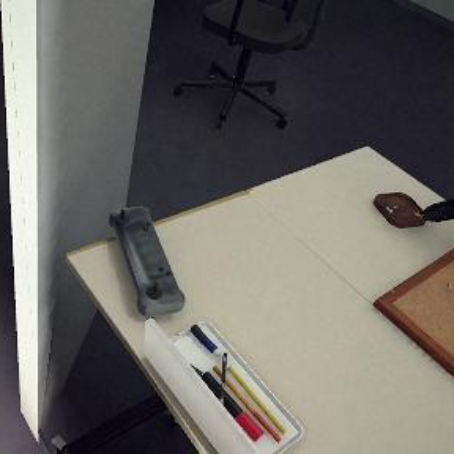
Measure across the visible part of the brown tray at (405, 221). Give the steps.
Actual size ≈ 9.5 cm
Edges: (383, 193), (416, 226)
Size in the image = √((416 − 383)² + (226 − 193)²) = 47 px
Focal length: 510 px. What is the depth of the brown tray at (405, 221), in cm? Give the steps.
Distance from the camera = focal length × actual size ÷ size in the image = 510 × 9.5 ÷ 47 = 103.1 cm
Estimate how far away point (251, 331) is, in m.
0.767
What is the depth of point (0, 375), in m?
1.480
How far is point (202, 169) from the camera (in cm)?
237.2
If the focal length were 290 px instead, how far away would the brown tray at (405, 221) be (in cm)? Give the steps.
Distance from the camera = focal length × actual size ÷ size in the image = 290 × 9.5 ÷ 47 = 58.6 cm
